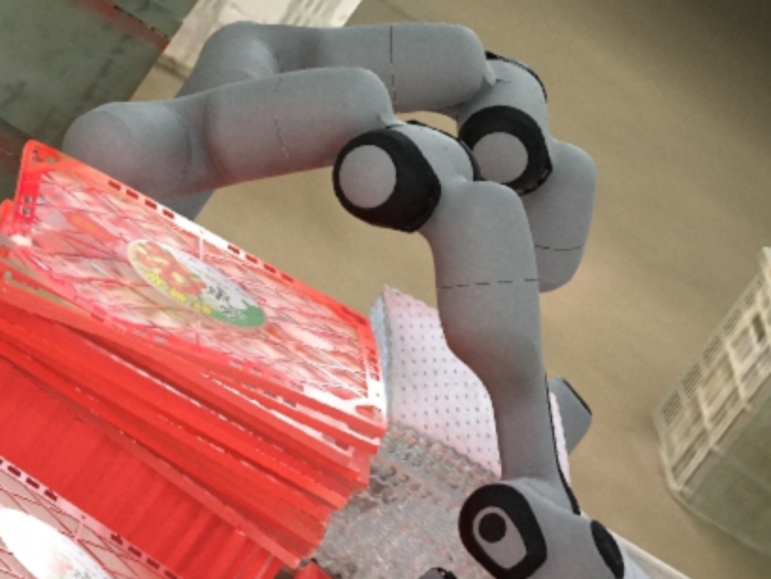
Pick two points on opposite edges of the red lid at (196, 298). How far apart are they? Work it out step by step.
Actual span ~ 42.8 cm
Opposite edges: (15, 199), (386, 402)
Span in the image = sqrt((386 - 15)**2 + (402 - 199)**2) = 423 px
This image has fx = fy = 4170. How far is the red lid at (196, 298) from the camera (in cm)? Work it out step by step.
Depth = focal length * actual span / span in the image = 4170 * 42.8 / 423 = 421.9 cm
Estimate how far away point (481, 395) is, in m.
4.836
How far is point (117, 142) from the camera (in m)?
4.559
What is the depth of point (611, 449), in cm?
642.4
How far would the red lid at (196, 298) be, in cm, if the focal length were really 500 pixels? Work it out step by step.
Depth = focal length * actual span / span in the image = 500 * 42.8 / 423 = 50.6 cm
